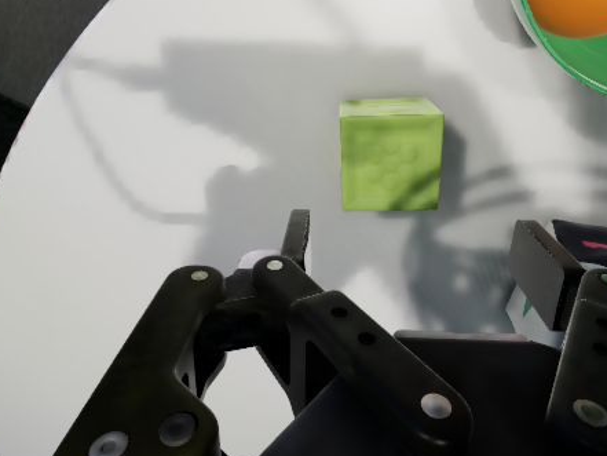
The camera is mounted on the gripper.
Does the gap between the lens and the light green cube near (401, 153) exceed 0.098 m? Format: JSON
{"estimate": true}
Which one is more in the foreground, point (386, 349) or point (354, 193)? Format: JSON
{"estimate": "point (386, 349)"}
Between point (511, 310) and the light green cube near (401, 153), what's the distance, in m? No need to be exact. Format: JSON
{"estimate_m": 0.16}
